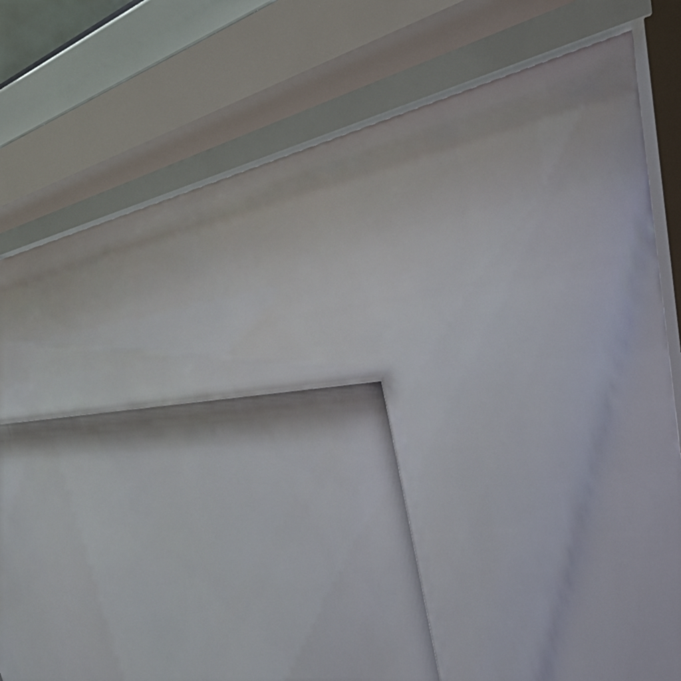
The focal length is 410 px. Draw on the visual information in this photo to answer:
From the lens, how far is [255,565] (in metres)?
0.144

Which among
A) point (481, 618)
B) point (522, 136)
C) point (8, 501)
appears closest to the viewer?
point (522, 136)

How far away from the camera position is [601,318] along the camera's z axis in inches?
3.50

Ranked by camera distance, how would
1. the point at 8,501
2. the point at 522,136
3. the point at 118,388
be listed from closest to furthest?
1. the point at 522,136
2. the point at 118,388
3. the point at 8,501

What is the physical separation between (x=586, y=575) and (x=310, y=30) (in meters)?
0.139

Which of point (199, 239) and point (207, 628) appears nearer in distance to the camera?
point (199, 239)

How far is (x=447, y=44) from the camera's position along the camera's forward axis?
86mm

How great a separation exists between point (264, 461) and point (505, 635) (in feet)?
0.276

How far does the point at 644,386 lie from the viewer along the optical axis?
0.088 meters

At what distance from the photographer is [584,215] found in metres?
0.087

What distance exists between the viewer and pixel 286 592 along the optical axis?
142 mm

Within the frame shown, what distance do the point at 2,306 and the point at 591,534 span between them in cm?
21.1

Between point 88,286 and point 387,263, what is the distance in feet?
0.349

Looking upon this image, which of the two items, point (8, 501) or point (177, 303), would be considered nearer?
point (177, 303)

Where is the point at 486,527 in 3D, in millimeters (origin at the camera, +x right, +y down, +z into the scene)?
(38, 49, 106)

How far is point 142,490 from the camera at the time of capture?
158 mm

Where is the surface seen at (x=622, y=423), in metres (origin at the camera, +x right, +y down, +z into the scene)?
(0.063, 0.019, 0.091)

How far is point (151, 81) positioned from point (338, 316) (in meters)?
0.073

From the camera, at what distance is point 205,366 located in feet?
0.424

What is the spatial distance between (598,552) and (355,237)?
0.097 metres

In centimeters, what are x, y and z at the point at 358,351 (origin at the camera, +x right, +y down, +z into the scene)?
(0.5, 0.3, 11.0)

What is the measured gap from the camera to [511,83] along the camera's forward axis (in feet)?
0.286

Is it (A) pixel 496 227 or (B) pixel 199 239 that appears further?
(B) pixel 199 239
